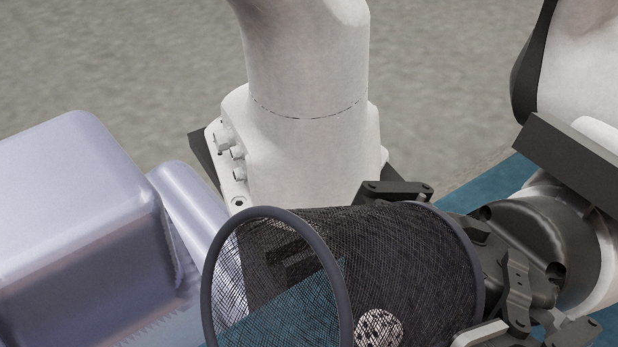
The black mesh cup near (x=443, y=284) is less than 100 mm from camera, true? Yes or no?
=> no
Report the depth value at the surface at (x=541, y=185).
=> Around 451 mm.
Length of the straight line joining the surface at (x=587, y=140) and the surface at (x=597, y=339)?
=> Estimated: 273 mm.
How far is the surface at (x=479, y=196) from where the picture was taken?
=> The camera is 744 mm from the surface at (x=479, y=196).
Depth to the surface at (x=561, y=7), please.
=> Close to 466 mm.
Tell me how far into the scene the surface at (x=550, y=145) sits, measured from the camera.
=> About 419 mm.
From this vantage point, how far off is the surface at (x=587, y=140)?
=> 420 mm or so.
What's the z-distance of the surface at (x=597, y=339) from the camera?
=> Approximately 618 mm.
